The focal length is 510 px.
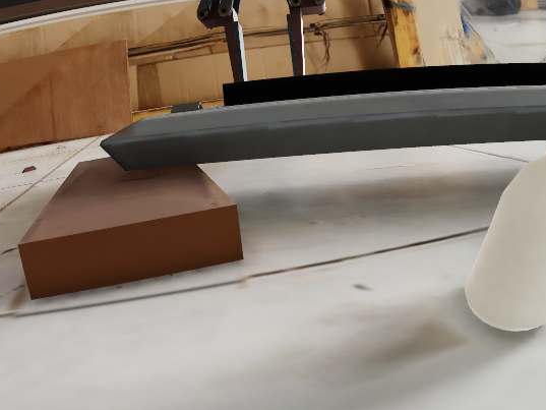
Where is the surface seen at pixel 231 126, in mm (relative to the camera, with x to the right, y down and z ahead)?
(-18, -33, 216)

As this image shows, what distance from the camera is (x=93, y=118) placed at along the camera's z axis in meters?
0.931

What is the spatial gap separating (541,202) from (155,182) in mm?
159

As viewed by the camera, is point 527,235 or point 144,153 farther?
point 144,153

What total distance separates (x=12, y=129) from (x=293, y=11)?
73.8 cm

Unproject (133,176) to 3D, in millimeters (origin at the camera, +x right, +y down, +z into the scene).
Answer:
(-66, -14, 237)

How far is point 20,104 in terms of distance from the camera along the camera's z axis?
901 millimetres

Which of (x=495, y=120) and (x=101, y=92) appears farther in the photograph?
(x=101, y=92)

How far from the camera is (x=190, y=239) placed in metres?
0.153

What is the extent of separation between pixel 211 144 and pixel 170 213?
74 millimetres

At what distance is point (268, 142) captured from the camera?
219 millimetres

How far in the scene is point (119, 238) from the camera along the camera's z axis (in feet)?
0.477

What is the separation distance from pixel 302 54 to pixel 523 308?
1.083 ft

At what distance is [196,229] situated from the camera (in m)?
0.153

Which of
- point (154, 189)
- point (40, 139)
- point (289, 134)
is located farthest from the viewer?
point (40, 139)

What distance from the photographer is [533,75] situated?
0.244m

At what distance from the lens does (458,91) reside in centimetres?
21.7
